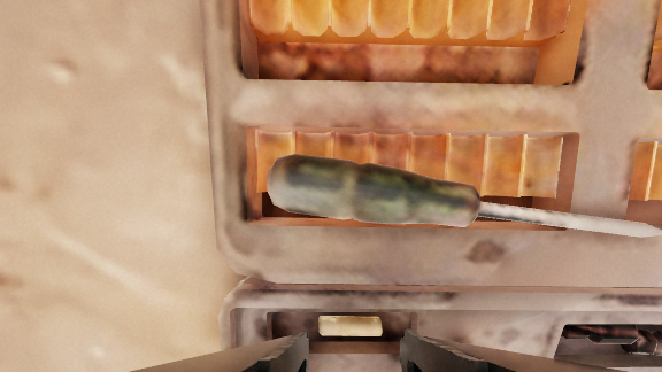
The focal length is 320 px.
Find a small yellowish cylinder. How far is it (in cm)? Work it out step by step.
Position in the image: (361, 325)
Endpoints: (318, 326), (381, 326)
Span in the image = 381 - 318 = 63 px
Actual span ~ 2.7 cm
Depth = focal length * actual span / span in the image = 320 * 2.7 / 63 = 13.7 cm
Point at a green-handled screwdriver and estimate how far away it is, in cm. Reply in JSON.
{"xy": [305, 184], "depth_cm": 9.6}
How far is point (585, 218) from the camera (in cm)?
10.6
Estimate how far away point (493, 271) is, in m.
0.11
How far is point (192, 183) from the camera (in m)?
0.14
